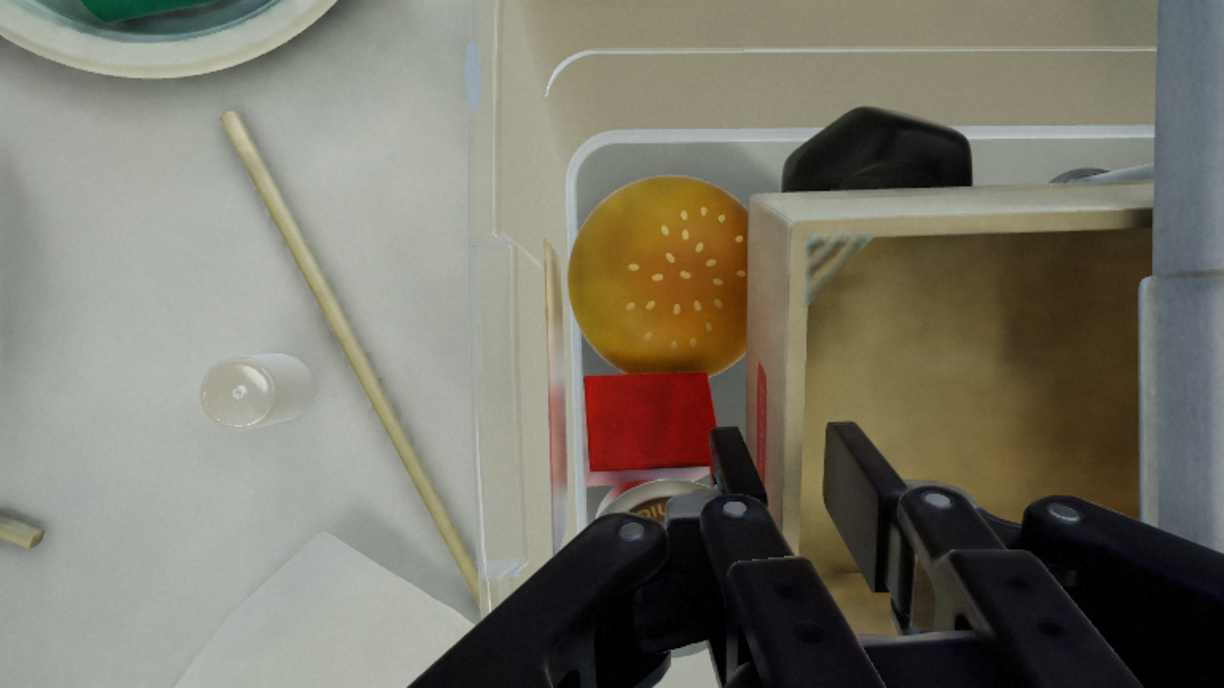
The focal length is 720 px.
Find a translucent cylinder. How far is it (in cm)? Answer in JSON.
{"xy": [222, 389], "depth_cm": 20.6}
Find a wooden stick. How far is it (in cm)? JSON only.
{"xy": [302, 258], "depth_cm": 23.6}
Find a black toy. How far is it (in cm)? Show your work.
Pixel: (883, 140)
Edges: (793, 150), (970, 144)
Span in pixels = sqrt((970 - 793)^2 + (150 - 144)^2) = 177 px
True span ≈ 5.0 cm
Depth = focal length * true span / span in pixels = 720 * 5.0 / 177 = 20.3 cm
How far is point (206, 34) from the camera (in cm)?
22.3
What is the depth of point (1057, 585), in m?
0.092
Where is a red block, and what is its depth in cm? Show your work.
Pixel: (678, 419)
Edges: (647, 374), (651, 478)
Span in pixels = sqrt((651 - 647)^2 + (478 - 374)^2) = 104 px
True span ≈ 3.3 cm
Depth = focal length * true span / span in pixels = 720 * 3.3 / 104 = 22.8 cm
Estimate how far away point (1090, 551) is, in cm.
11.0
